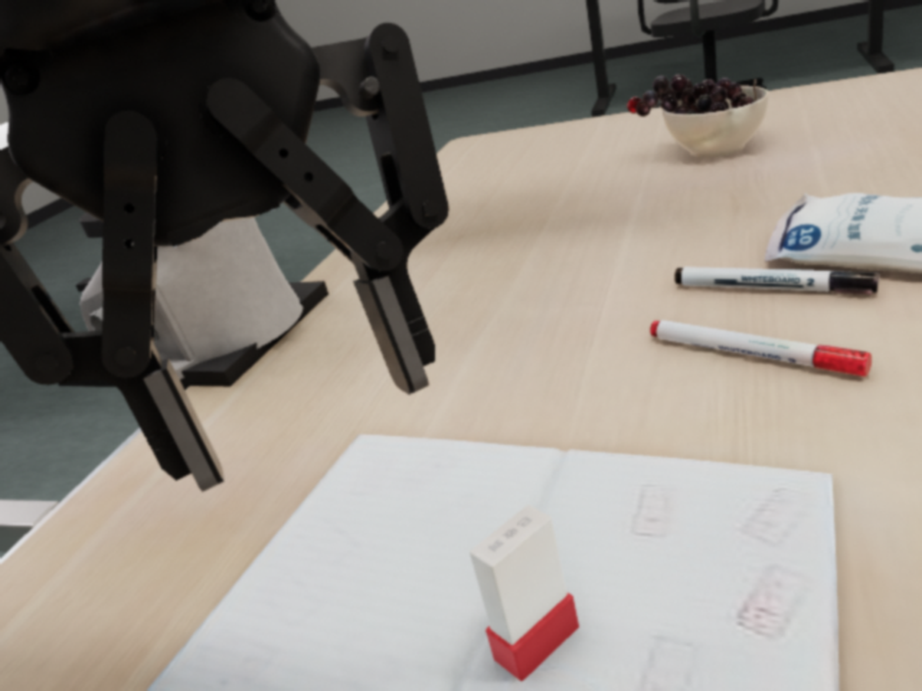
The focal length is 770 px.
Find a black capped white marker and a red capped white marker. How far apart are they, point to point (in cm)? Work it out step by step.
Black capped white marker: at (801, 284), depth ≈ 56.3 cm
Red capped white marker: at (703, 339), depth ≈ 52.2 cm
Gap in the image plane ≈ 9.4 cm
Depth gap = 56.3 − 52.2 = 4.1 cm
Distance = √(gap in the image plane² + depth gap²) = √(9.4² + 4.1²) = 10.3 cm
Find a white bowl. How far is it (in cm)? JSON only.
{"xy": [705, 140], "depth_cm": 86.1}
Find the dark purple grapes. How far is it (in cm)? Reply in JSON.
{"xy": [725, 87], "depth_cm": 89.2}
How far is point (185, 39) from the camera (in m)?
0.20
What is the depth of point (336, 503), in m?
0.46
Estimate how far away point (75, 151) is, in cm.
19.7
